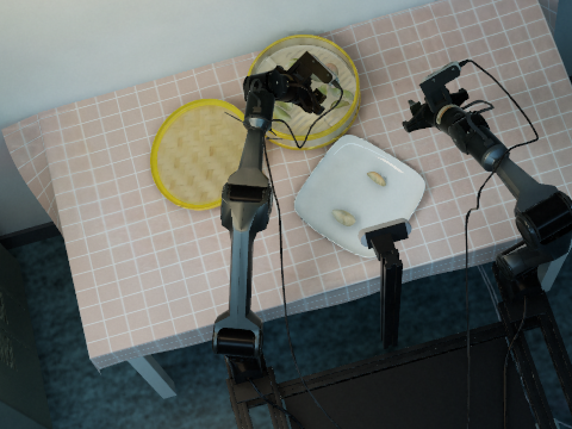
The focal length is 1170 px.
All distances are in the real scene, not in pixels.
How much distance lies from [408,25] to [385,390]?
2.791 ft

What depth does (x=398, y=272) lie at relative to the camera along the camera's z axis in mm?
1965

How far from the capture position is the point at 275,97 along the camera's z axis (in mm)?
2389

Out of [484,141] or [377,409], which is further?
[377,409]

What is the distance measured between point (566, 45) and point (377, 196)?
2.973 feet

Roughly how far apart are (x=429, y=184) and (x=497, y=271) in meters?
0.252

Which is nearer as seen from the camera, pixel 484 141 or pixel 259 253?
pixel 484 141

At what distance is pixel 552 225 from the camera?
205.2cm

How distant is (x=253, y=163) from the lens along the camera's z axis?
229.7 cm

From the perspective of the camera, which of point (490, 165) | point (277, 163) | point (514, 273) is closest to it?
point (490, 165)

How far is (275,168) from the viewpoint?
2.619 metres

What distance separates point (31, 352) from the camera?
3.139 metres

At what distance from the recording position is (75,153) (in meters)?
2.669

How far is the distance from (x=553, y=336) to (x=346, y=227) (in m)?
0.495

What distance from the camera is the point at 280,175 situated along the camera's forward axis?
261.3 cm

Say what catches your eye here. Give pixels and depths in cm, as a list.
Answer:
- yellow rimmed bamboo steamer basket (318, 138): 258.2 cm

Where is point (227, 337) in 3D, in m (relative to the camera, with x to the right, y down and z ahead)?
(-0.117, 0.244, 2.311)

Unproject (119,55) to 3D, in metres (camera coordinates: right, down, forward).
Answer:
(-0.367, -0.351, 2.570)
